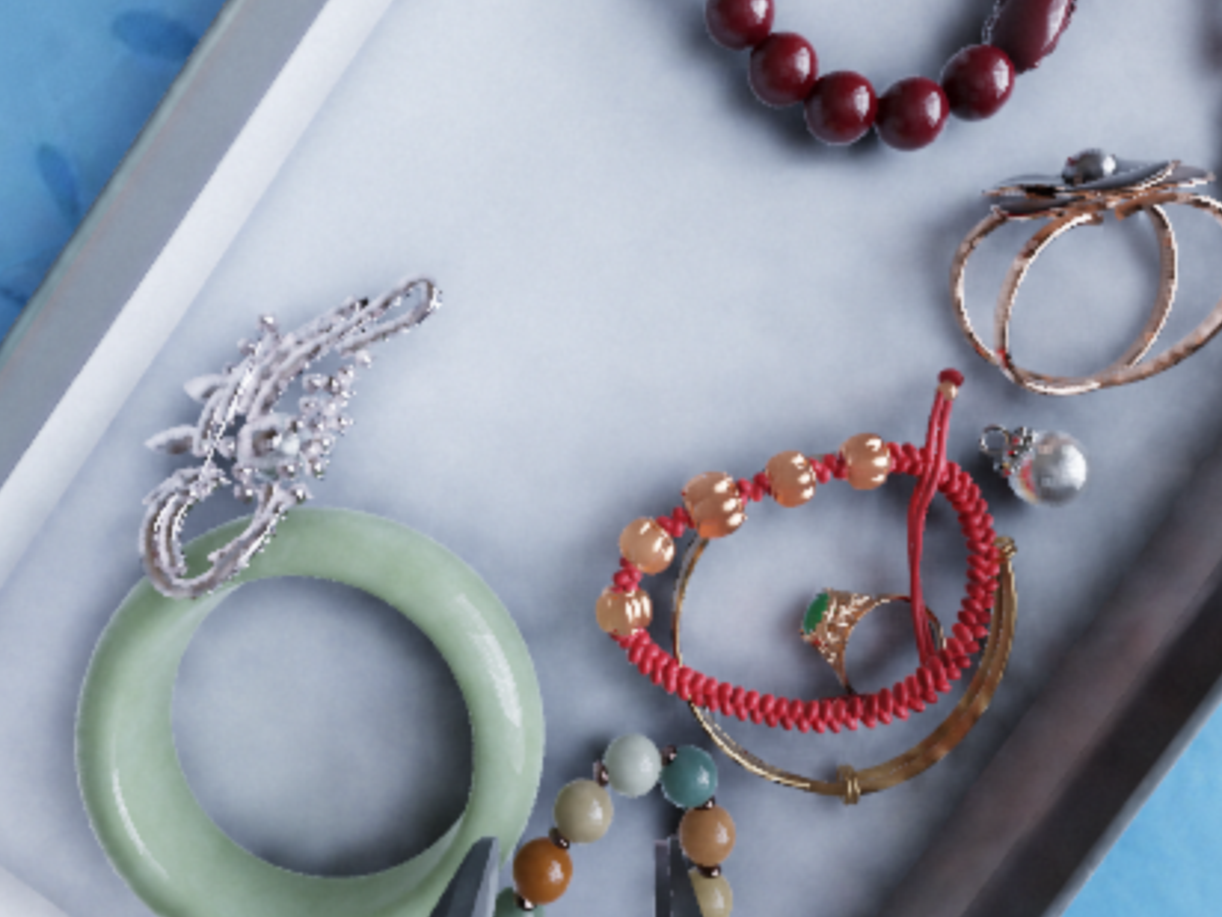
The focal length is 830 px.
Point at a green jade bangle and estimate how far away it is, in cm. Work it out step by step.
Position in the image: (419, 580)
Opposite edges: (99, 845), (524, 646)
Span in the image = sqrt((524 - 99)^2 + (845 - 646)^2) = 469 px
Actual span: about 7.8 cm
Distance = focal length * actual span / span in the image = 830 * 7.8 / 469 = 13.8 cm
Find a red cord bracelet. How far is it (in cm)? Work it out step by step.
Position in the image: (716, 508)
Opposite edges: (638, 667), (990, 516)
Span in the image = sqrt((990 - 638)^2 + (667 - 516)^2) = 383 px
Actual span: about 6.6 cm
Distance = focal length * actual span / span in the image = 830 * 6.6 / 383 = 14.3 cm
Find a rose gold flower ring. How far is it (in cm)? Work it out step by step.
Position in the image: (1087, 179)
Opposite edges: (1061, 172), (1141, 379)
Span in the image = sqrt((1141 - 1061)^2 + (379 - 172)^2) = 222 px
Actual span: about 3.8 cm
Distance = focal length * actual span / span in the image = 830 * 3.8 / 222 = 14.2 cm
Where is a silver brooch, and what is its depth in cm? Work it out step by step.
Position in the image: (280, 360)
Opposite edges: (151, 582), (340, 303)
Span in the image = sqrt((340 - 151)^2 + (582 - 303)^2) = 337 px
Actual span: about 5.6 cm
Distance = focal length * actual span / span in the image = 830 * 5.6 / 337 = 13.8 cm
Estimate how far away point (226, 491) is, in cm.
15.5
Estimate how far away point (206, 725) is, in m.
0.157
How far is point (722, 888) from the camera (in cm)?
14.7
